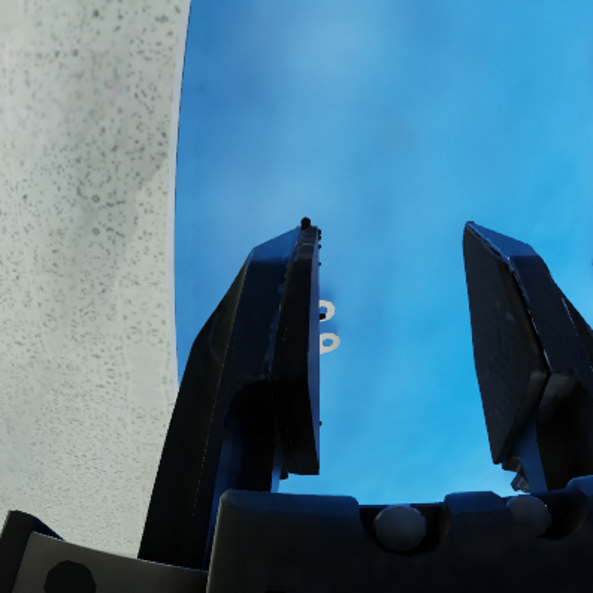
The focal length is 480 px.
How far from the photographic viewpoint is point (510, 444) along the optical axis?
0.069 meters

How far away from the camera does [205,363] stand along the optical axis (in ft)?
0.231

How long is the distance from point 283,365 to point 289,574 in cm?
3.6

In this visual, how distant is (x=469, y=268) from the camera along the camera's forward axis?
9.5 centimetres

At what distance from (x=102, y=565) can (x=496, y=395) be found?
0.064 meters

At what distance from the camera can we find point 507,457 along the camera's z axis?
0.235 ft

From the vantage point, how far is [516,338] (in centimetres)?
6.4

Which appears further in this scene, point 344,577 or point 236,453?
point 236,453

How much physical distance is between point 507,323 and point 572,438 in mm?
21

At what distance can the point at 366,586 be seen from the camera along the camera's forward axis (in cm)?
2.5

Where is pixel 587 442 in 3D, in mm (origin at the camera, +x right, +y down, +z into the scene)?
(36, 20, 51)

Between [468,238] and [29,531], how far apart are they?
93mm

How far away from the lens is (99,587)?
0.114 ft

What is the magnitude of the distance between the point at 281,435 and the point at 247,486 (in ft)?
0.044

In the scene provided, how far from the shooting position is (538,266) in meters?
0.070

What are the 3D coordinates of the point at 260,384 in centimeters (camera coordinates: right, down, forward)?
(-0.5, 1.1, 6.0)

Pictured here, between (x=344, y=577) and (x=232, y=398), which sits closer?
(x=344, y=577)

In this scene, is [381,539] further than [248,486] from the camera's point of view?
No

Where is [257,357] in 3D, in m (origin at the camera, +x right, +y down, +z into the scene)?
(-0.005, 0.008, 0.062)

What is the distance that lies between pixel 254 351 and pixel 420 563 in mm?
40

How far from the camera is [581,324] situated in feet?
0.224
